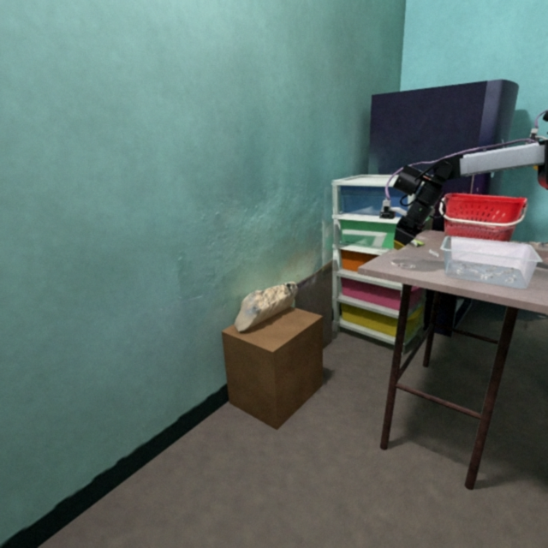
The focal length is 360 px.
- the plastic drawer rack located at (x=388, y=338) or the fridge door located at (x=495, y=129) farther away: plastic drawer rack
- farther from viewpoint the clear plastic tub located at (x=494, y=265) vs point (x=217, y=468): point (x=217, y=468)
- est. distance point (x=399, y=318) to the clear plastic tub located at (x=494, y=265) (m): 0.32
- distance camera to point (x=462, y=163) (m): 0.93
